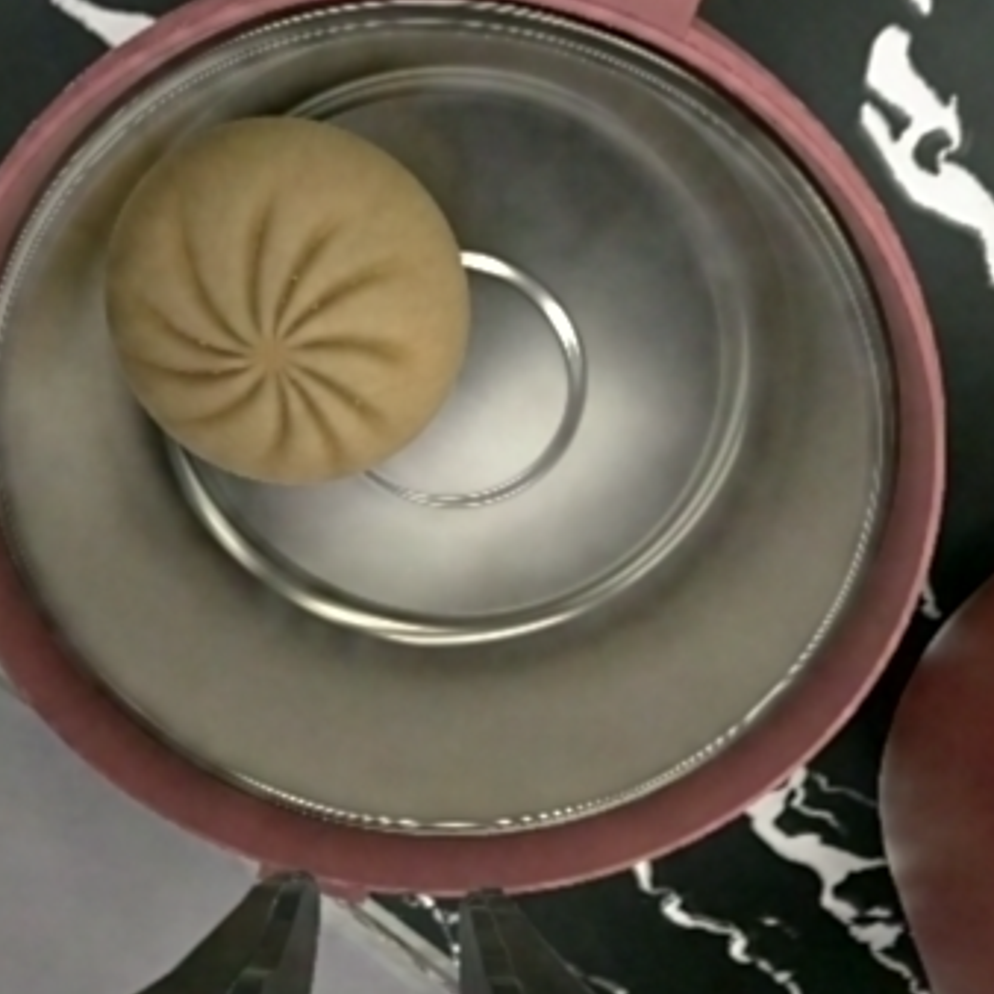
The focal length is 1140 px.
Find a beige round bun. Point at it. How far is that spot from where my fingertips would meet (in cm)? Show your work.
Where the fingertips would meet: pixel (382, 873), depth ≈ 13.7 cm
Beige round bun: pixel (322, 245), depth ≈ 16.7 cm
Forward = object depth - fingertip depth = 16.7 - 13.7 = 3.0 cm
Right of the fingertips ≈ -1.1 cm
Down from the fingertips ≈ -8.6 cm
Total distance = sqrt(forward^2 + right^2 + down^2) = sqrt(3.0^2 + (-1.1)^2 + (-8.6)^2) = 9.2 cm
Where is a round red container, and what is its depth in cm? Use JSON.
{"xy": [442, 698], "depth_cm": 23.4}
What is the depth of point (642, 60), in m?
0.138
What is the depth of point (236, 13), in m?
0.126
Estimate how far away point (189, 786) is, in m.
0.200
